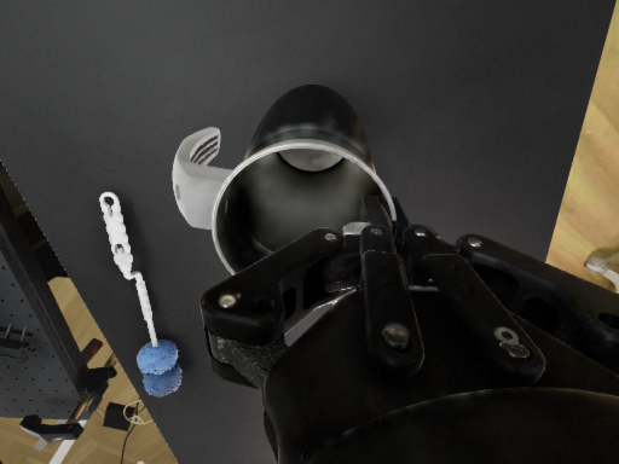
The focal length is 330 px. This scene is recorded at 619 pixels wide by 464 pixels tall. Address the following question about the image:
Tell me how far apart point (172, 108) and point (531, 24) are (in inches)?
15.08

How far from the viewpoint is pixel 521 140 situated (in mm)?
380

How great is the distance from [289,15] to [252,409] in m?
0.643

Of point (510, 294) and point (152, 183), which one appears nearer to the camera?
point (510, 294)

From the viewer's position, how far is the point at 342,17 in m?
0.324

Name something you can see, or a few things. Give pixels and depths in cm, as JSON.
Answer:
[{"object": "bottle brush", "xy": [158, 361], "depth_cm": 49.8}]

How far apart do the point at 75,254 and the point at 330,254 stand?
48.7 centimetres

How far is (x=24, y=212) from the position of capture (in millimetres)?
624

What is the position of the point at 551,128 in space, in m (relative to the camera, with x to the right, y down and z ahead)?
(0.276, -0.118, 0.373)

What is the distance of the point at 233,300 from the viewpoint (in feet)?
0.291

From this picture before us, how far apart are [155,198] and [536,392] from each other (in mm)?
447

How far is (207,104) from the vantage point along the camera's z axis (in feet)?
1.197

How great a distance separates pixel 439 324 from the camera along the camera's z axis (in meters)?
0.086

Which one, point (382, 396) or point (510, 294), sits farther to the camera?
point (510, 294)

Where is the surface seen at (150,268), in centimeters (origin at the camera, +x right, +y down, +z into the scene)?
(-23.1, 5.4, 47.5)

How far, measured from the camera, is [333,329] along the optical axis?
0.084 m

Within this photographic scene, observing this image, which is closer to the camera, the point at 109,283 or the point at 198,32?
the point at 198,32

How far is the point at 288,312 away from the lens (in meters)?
0.113
